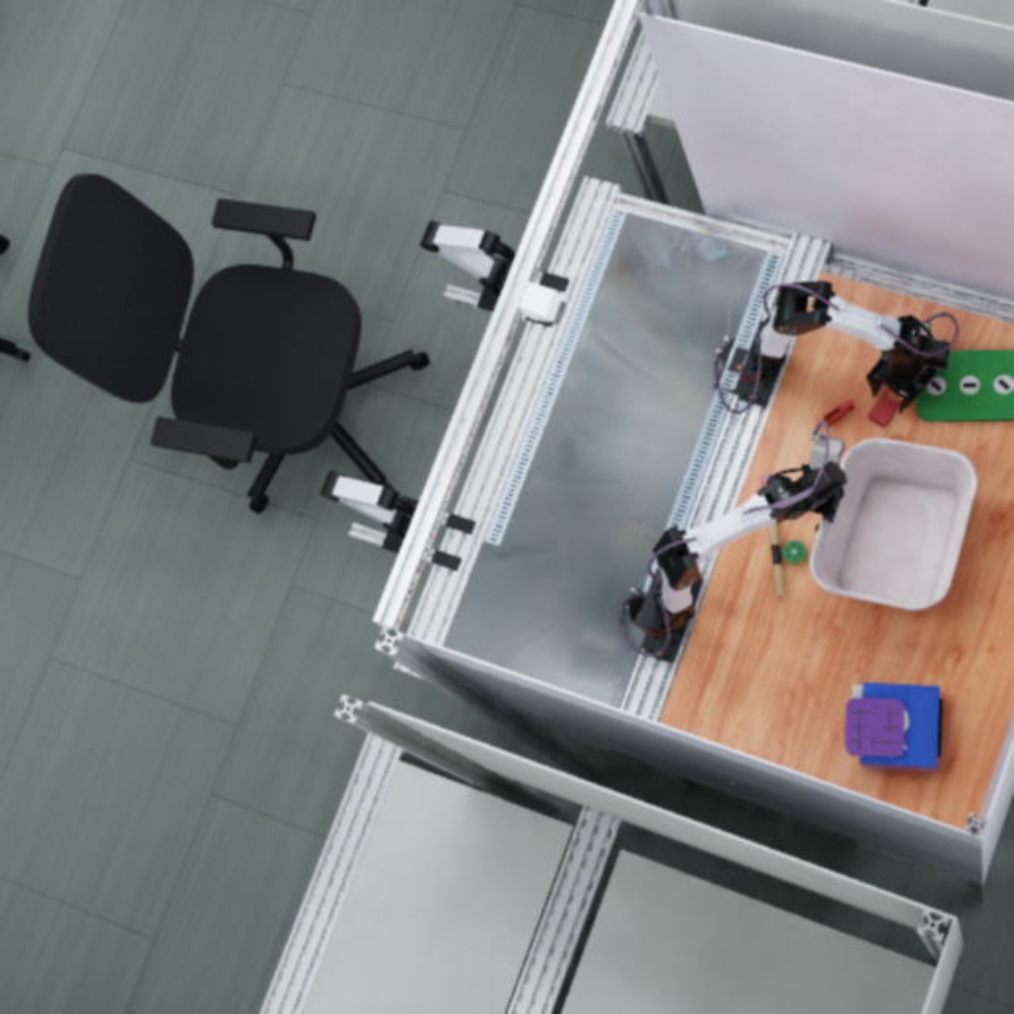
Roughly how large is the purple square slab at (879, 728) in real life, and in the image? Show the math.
True size ≈ 12.2 cm
Edge pixels: (844, 728), (904, 728)
Size in the image = 904 − 844 = 60 px
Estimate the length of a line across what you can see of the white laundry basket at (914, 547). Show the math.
True size ≈ 34.6 cm
Edge pixels: (872, 601), (914, 443)
Size in the image = √((914 − 872)² + (601 − 443)²) = 163 px
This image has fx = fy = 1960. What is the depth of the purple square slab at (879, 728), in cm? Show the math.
Distance from the camera = focal length × true size ÷ size in the image = 1960 × 12.2 ÷ 60 = 398.5 cm
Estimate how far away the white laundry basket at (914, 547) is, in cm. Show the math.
Distance from the camera = focal length × true size ÷ size in the image = 1960 × 34.6 ÷ 163 = 416.0 cm
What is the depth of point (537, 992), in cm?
418.4
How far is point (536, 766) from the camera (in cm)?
335.9
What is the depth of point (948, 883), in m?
4.771
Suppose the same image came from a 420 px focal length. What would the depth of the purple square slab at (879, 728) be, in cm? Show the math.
Distance from the camera = focal length × true size ÷ size in the image = 420 × 12.2 ÷ 60 = 85.4 cm
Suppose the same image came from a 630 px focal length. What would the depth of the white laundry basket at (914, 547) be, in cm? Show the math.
Distance from the camera = focal length × true size ÷ size in the image = 630 × 34.6 ÷ 163 = 133.7 cm
